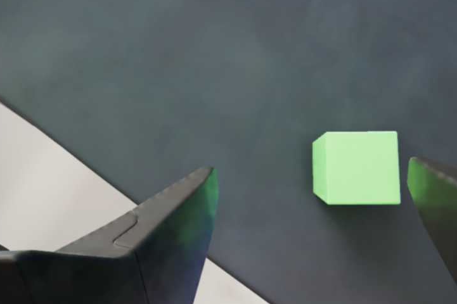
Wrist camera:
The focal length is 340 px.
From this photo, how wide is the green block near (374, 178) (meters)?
0.028 m
